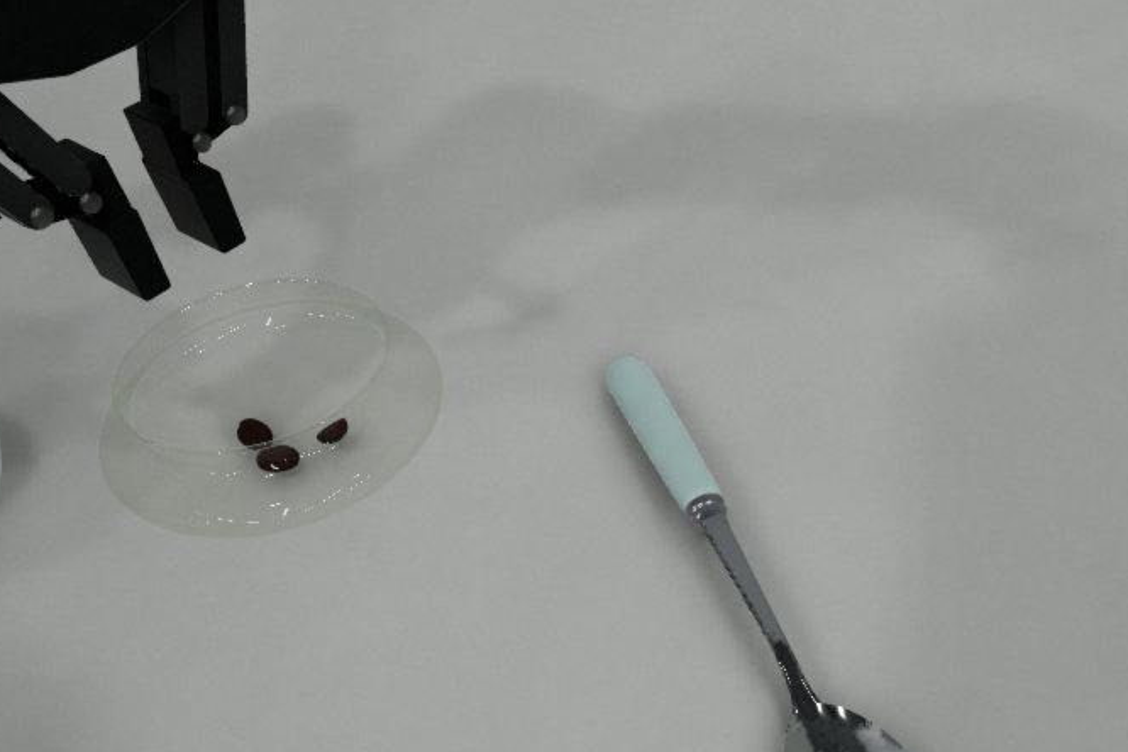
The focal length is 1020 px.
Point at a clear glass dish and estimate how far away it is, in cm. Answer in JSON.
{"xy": [209, 371], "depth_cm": 30.1}
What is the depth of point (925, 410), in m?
0.28
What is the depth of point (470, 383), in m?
0.30
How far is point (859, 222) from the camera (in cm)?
34.5
